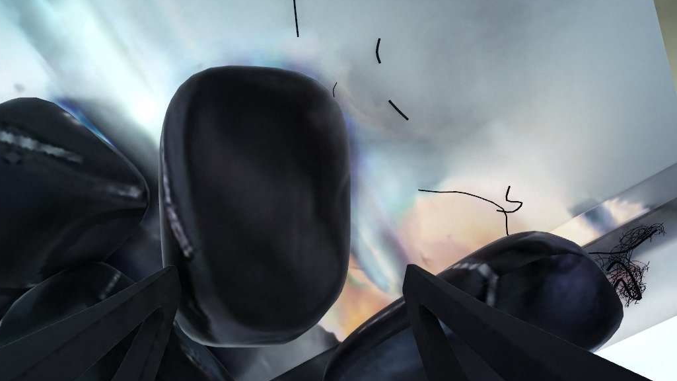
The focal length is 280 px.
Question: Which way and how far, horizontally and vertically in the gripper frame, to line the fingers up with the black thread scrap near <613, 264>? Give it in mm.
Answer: Right 180 mm, then down 27 mm

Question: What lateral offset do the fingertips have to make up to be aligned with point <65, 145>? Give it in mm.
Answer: Left 89 mm

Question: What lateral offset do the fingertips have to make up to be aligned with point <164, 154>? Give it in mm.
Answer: Left 46 mm

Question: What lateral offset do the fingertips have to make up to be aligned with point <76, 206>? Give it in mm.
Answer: Left 85 mm

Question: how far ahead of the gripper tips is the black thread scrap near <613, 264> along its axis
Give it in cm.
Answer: Around 3.5 cm

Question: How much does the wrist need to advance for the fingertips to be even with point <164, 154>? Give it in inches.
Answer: Around 0.5 in

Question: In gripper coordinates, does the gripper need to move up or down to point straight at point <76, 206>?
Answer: Up

